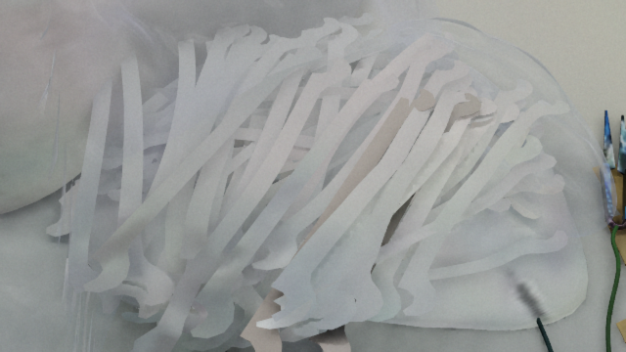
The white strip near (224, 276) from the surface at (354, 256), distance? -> 68 mm
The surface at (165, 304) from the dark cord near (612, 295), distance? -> 281 mm
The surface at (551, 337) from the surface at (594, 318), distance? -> 34 mm
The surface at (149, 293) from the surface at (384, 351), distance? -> 148 mm
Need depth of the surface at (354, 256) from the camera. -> 413 mm
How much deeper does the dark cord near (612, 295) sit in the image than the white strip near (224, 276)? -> 98 mm
